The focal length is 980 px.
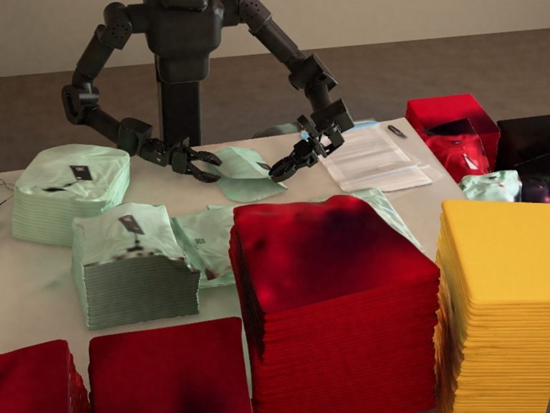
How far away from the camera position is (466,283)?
2.14 m

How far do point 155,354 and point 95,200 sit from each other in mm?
785

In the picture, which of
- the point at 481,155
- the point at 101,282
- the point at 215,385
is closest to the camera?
the point at 215,385

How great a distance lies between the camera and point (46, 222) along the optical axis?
2998mm

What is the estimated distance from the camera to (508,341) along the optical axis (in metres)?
2.16

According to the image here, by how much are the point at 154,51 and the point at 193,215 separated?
74.5cm

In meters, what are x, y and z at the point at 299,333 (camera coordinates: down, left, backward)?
(0.289, -0.057, -2.239)

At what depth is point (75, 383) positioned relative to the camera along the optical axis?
7.525 feet

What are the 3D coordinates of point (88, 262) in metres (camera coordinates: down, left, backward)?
(0.147, 0.495, -2.595)

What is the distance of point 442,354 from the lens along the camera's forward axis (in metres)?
2.41

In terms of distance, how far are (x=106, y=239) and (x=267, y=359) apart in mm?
693

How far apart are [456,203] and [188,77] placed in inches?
56.42

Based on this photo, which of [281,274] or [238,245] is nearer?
[281,274]

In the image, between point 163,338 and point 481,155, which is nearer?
point 163,338

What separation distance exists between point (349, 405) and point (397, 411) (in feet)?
0.46

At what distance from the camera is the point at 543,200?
4260mm

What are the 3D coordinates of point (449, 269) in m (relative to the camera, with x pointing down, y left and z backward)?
(0.149, -0.411, -2.307)

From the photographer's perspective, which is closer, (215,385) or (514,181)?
(215,385)

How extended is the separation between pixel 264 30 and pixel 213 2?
210mm

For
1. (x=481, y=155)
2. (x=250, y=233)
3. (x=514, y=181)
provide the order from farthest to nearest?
(x=481, y=155)
(x=514, y=181)
(x=250, y=233)

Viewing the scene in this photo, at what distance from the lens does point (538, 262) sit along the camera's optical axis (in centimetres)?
219.0

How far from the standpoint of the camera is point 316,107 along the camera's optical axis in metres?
3.32

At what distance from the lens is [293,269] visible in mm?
2289
